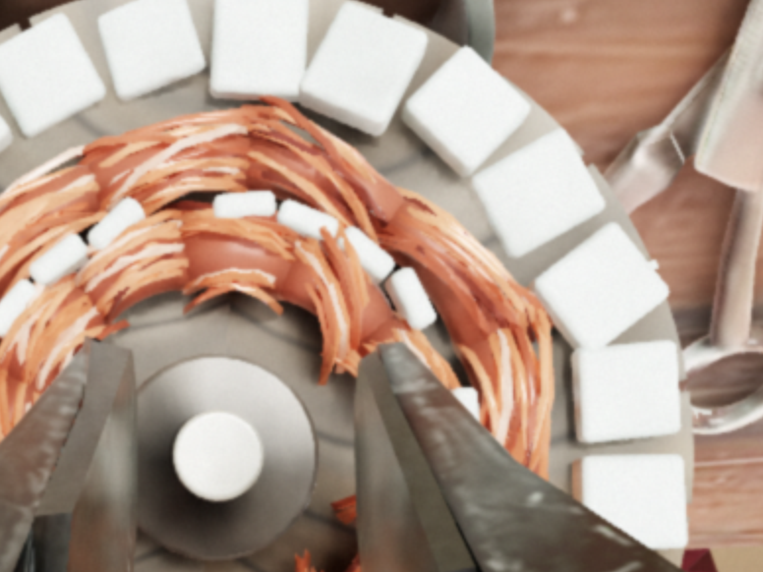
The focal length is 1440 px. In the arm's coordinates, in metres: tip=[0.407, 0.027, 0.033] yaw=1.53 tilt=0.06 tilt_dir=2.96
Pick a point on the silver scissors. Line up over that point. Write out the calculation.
Silver scissors: at (720, 118)
Where the gripper would land: (231, 26)
Error right in the image ≈ 0.071 m
Error up in the image ≈ -0.036 m
Image right, in the arm's axes = (cos(yaw), sin(yaw)) = (cos(1.53), sin(1.53)) = (0.041, 0.999)
Image up, in the arm's axes = (-sin(yaw), cos(yaw)) = (-0.999, 0.041)
Move = error right × image right + error up × image up = 0.071 × (0.041, 0.999) + (-0.036) × (-0.999, 0.041) = (0.039, 0.069) m
Goal = tip + move = (0.407, 0.027) + (0.039, 0.069) = (0.446, 0.096) m
Length of the move = √(0.039² + 0.069²) = 0.079 m
Lined up before the move (within 0.02 m)? 0.079 ≥ 0.02, so no
